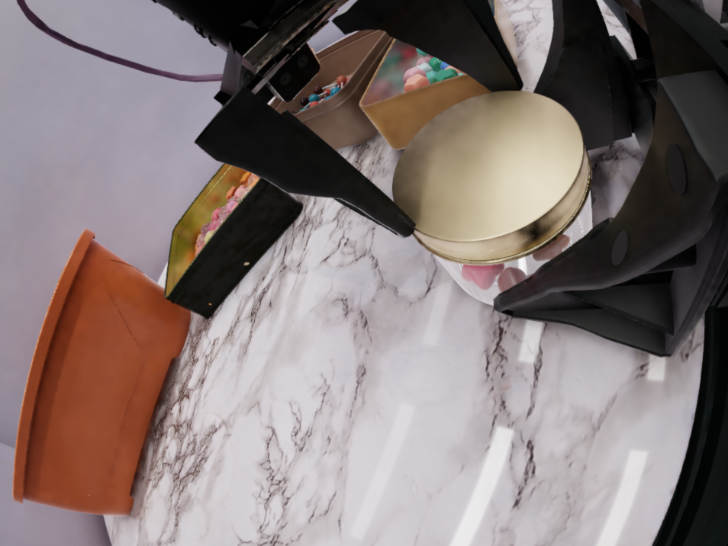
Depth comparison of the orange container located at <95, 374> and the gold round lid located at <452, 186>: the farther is the orange container.
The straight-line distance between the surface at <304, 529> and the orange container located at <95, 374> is 26.8 cm.
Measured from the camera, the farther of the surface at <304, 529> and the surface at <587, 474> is the surface at <304, 529>.
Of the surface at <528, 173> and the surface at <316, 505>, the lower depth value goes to the surface at <528, 173>.
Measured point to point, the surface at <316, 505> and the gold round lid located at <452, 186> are 18.0 cm apart.
